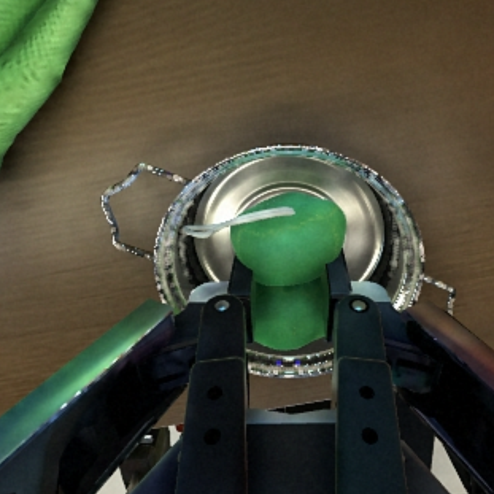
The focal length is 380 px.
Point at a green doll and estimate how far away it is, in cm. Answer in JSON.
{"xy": [280, 248], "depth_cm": 12.1}
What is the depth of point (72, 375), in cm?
8.5
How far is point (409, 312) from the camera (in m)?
0.103
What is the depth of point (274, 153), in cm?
12.8
